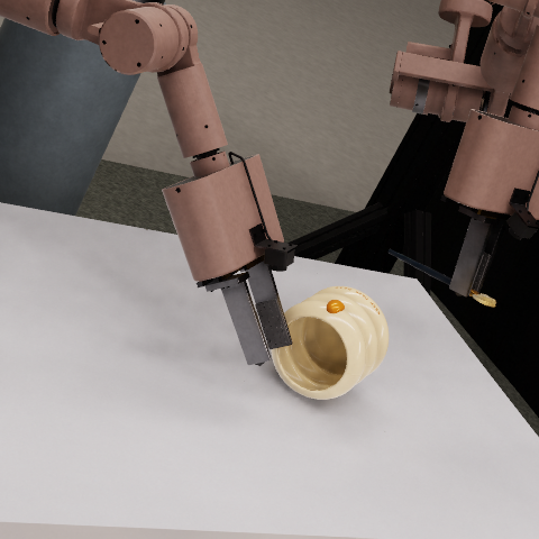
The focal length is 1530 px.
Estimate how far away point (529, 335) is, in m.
3.37
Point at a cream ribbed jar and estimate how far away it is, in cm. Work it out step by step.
Location: (326, 340)
Opposite edges: (278, 372), (382, 313)
Size in the image = √((382 - 278)² + (372 - 313)²) = 120 px
Physical size ≈ 12.8 cm
Distance from the camera = focal length × physical size / size in the image = 1530 × 12.8 / 120 = 163.2 cm
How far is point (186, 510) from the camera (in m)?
1.33
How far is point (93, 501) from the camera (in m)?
1.28
